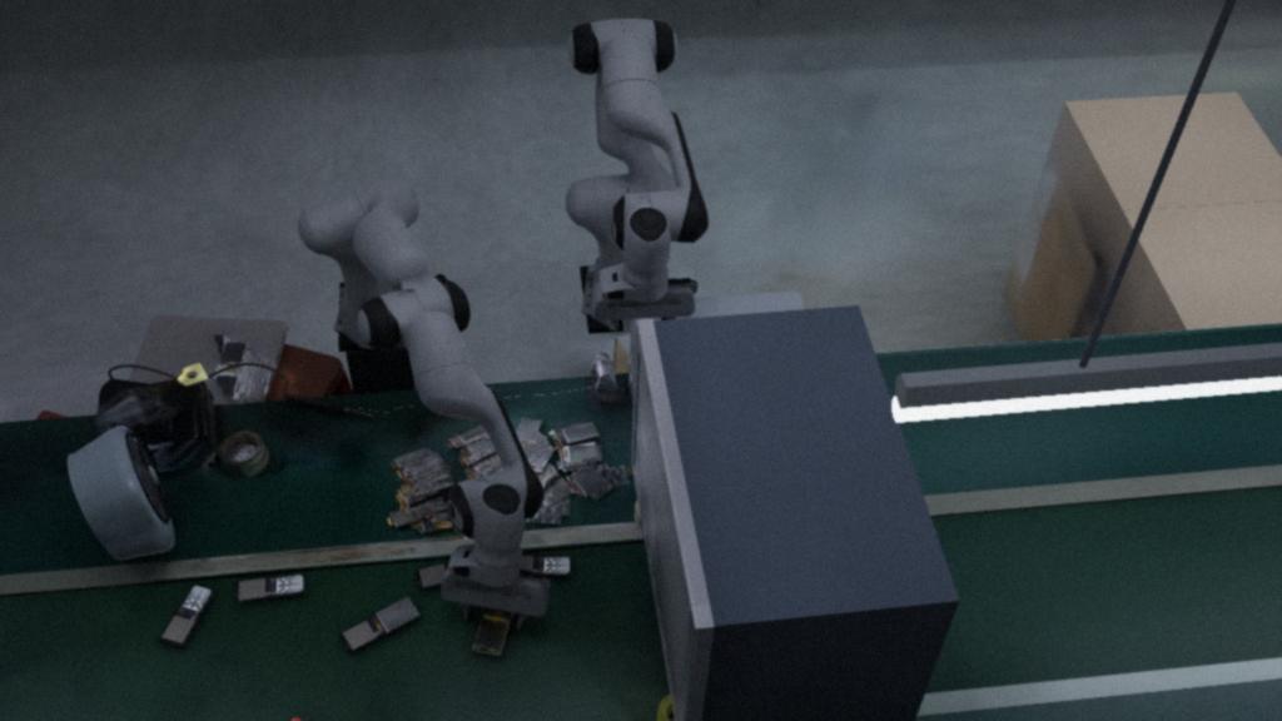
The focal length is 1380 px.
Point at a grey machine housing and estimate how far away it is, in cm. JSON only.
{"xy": [744, 526], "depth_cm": 223.3}
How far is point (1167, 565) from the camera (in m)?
2.770
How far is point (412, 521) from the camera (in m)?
2.755
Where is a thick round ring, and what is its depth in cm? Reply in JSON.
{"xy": [229, 441], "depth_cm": 284.9}
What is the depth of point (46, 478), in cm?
281.8
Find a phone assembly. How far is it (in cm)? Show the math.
Location: (268, 590)
Edges: (235, 593), (304, 583)
Size in pixels = sqrt((304 - 235)^2 + (593 - 583)^2) = 70 px
True size: about 13.0 cm
Distance = focal length * true size / size in pixels = 1380 * 13.0 / 70 = 256.3 cm
